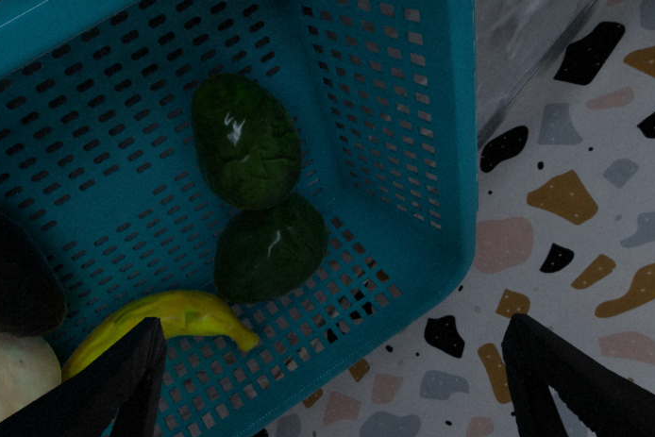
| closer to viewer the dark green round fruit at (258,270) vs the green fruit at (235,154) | The green fruit |
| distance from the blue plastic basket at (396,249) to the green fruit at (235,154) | 145 mm |
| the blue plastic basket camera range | 355 mm |
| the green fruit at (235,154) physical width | 55 mm |
